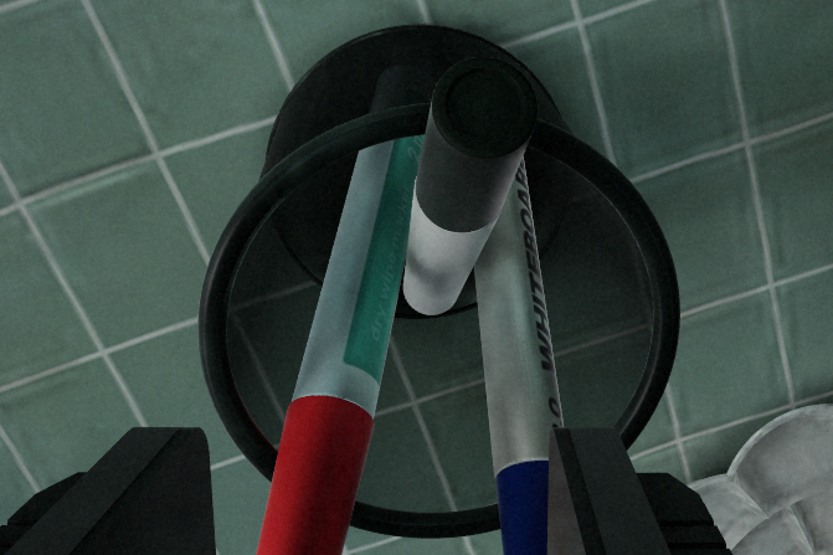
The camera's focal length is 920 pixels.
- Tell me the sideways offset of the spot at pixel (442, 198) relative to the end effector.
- 0.5 cm right.
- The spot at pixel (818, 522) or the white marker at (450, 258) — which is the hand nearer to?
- The white marker at (450, 258).
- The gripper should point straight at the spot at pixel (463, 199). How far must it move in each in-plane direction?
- 0.9 cm right, then 2.8 cm up.
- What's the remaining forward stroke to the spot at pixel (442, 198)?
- 5.3 cm.
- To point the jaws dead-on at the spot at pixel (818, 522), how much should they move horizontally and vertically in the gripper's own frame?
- 13.1 cm right, then 10.9 cm down.
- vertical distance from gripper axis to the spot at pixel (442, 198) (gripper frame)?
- 2.8 cm up.
